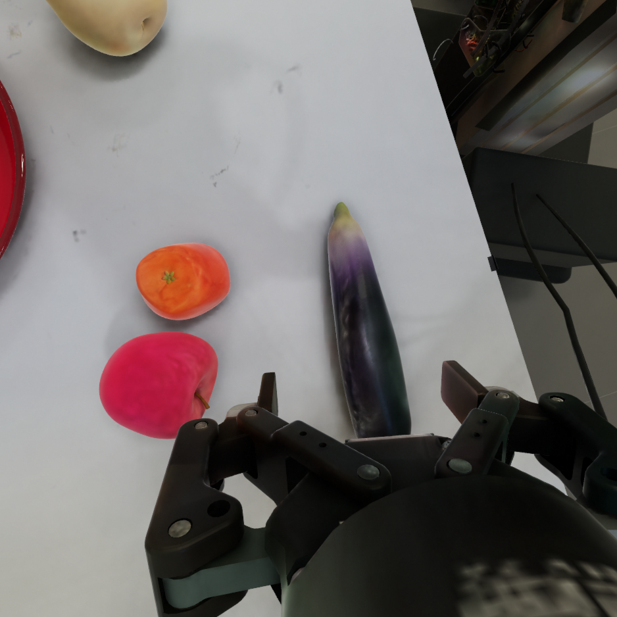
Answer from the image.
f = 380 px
Determine the distance from the red round fruit at (143, 379) to the point at (407, 132). -> Going straight from the red round fruit at (143, 379) to the point at (407, 132) covers 27.6 centimetres.
Quick check: how far is the orange mandarin at (195, 282) from the purple eggplant at (371, 376)? -> The orange mandarin at (195, 282) and the purple eggplant at (371, 376) sit about 14.2 centimetres from each other.
So how far away from us is the purple eggplant at (371, 376) in this picture? -> Looking through the camera, the purple eggplant at (371, 376) is about 27.5 centimetres away.
Depth reading at the red round fruit at (143, 379)? -> The scene depth at the red round fruit at (143, 379) is 22.9 centimetres.
Is the point at (291, 2) farther from the camera than the orange mandarin at (195, 282), or is it the other way around? -> Between the point at (291, 2) and the orange mandarin at (195, 282), the more distant from the lens is the point at (291, 2).
